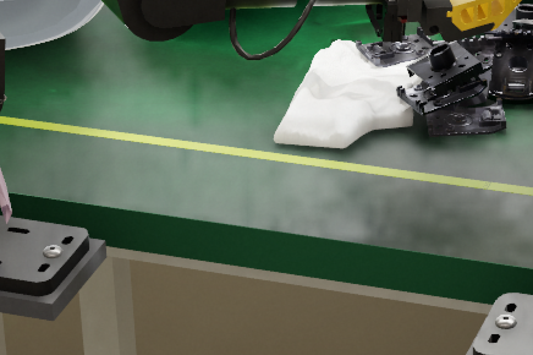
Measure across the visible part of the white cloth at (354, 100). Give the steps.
Physical span ~ 8.3 cm
Opposite edges: (298, 88), (413, 114)
Span in pixels = sqrt((413 - 298)**2 + (114 - 88)**2) = 118 px
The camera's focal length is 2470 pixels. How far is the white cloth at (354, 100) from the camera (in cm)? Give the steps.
Distance = focal length * physical span / span in pixels = 2470 * 8.3 / 118 = 173.7 cm
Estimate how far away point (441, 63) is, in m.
1.67
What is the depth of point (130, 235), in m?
1.60
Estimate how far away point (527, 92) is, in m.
1.69
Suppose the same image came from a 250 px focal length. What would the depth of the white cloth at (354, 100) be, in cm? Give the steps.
Distance = focal length * physical span / span in pixels = 250 * 8.3 / 118 = 17.6 cm
